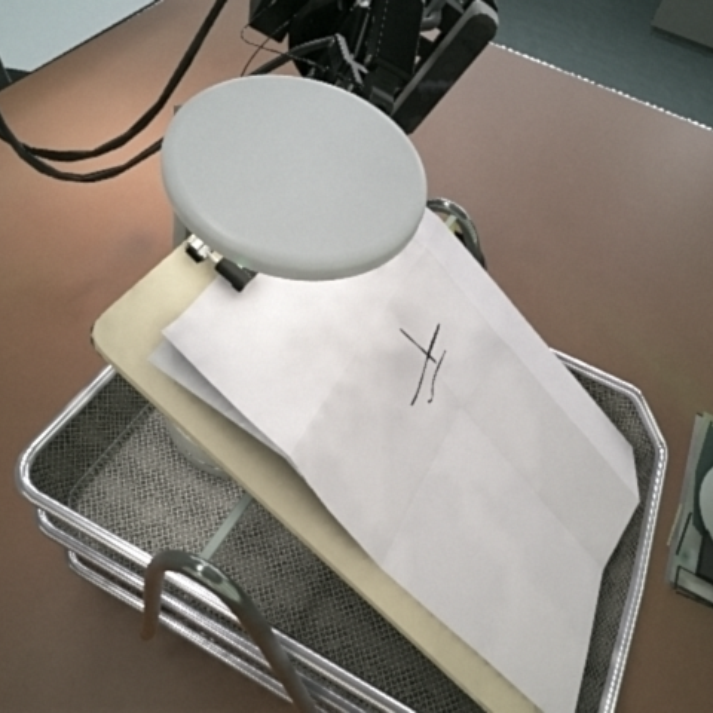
How broad is the white desk lamp located at <351, 210>? Answer in millimeters. Roughly 112 mm
Estimate the distance between the camera and the white desk lamp located at <351, 210>. Answer in millimeters. Roughly 277 mm
